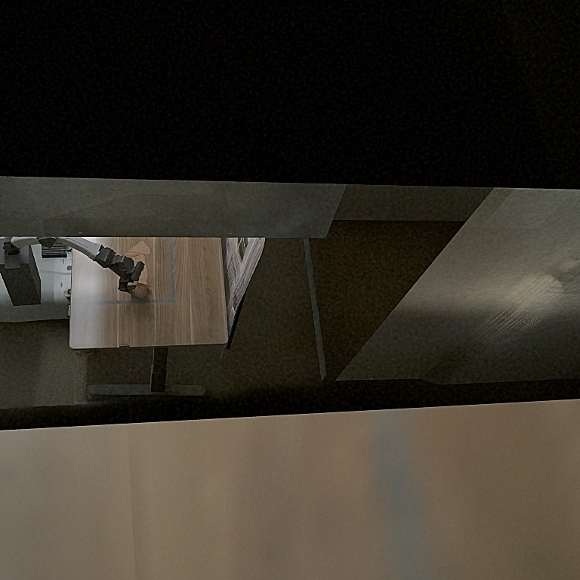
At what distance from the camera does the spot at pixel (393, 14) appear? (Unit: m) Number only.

2.16

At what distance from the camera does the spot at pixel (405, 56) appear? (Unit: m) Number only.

2.09

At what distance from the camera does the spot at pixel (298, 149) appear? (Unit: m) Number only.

1.86

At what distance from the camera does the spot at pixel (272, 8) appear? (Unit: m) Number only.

2.07

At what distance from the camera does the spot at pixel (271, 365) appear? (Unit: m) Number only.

4.20

